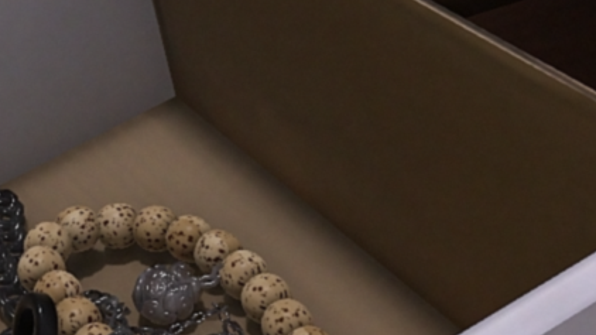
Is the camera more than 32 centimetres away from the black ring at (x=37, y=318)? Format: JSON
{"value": false}
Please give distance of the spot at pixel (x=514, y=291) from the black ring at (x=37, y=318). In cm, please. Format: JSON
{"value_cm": 8.8}
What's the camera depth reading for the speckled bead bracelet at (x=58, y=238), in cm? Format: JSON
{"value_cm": 27.5}
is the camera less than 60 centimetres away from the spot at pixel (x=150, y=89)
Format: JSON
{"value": true}
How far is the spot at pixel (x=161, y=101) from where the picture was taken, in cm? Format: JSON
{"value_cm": 33.3}
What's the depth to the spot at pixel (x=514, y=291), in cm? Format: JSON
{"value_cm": 23.2}
